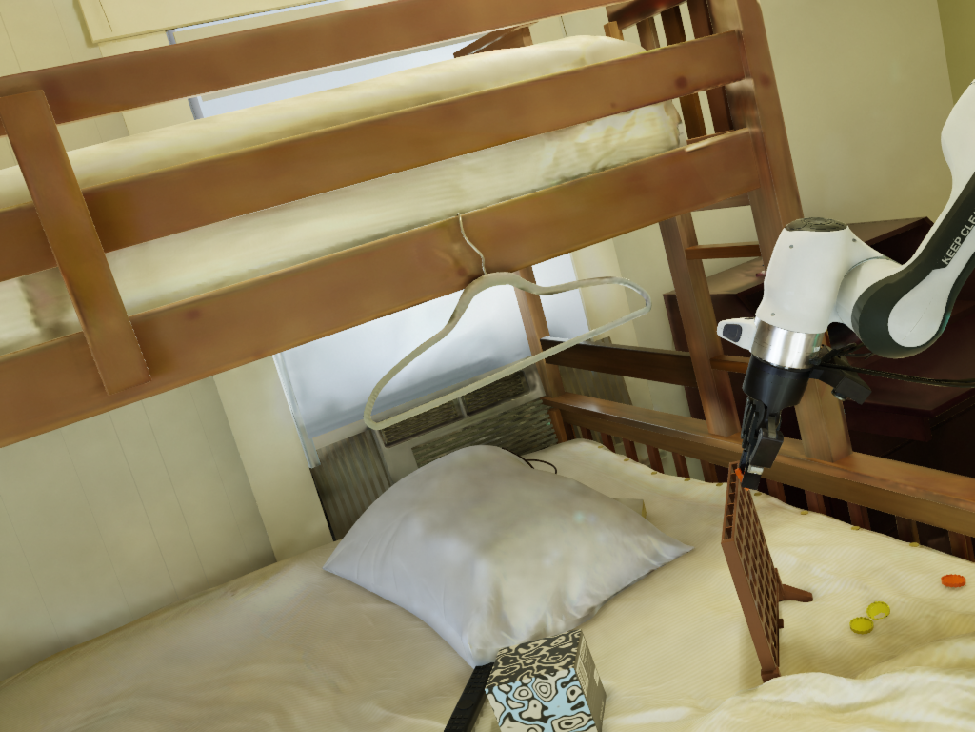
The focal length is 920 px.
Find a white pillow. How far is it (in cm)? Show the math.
Pixel: (466, 518)
Endpoints: (450, 645), (562, 475)
Apparent size = sqrt((562 - 450)^2 + (645 - 475)^2) = 204 px
True size: about 38.6 cm
Depth = focal length * true size / apparent size = 920 * 38.6 / 204 = 174.1 cm
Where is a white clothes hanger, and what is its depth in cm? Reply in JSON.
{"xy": [487, 279], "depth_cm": 128.7}
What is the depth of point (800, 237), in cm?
110.7
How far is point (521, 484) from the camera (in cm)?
175.7
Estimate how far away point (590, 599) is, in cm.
158.3
